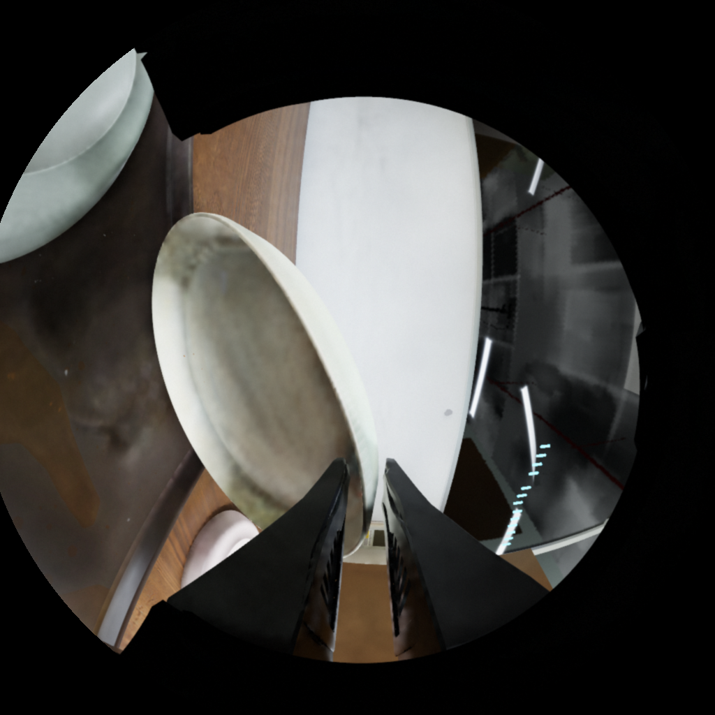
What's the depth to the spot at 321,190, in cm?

45.4 cm

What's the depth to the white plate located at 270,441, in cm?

12.7 cm

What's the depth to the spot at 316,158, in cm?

43.7 cm

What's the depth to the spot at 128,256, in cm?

11.6 cm

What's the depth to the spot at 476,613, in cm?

2.1 cm

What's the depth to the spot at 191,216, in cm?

7.6 cm

